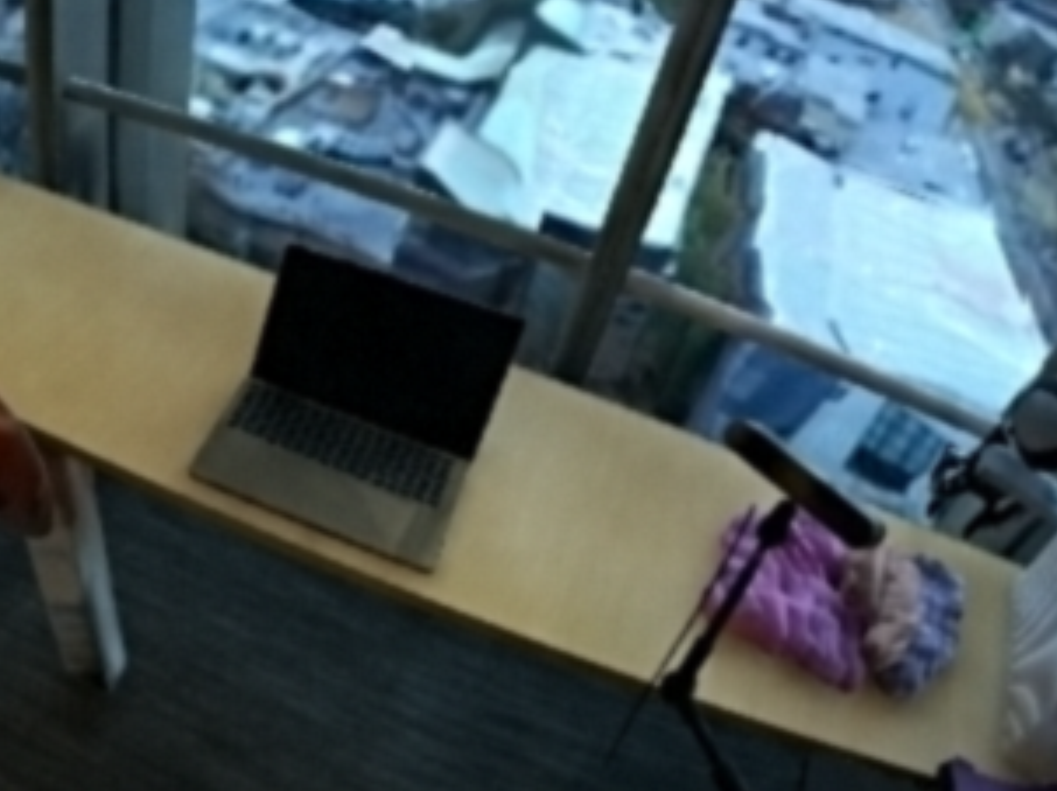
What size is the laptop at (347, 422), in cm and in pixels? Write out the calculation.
Physical size ≈ 34.5 cm
Opposite edges: (308, 528), (401, 276)
Apparent size = √((401 - 308)² + (528 - 276)²) = 269 px
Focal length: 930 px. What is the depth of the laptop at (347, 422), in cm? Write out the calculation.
Depth = focal length × physical size / apparent size = 930 × 34.5 / 269 = 119.3 cm
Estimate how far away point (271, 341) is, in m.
1.248
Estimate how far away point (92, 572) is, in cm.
138.3
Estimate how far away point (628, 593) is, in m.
1.158
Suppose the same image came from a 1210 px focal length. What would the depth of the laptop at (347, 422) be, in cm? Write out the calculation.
Depth = focal length × physical size / apparent size = 1210 × 34.5 / 269 = 155.2 cm
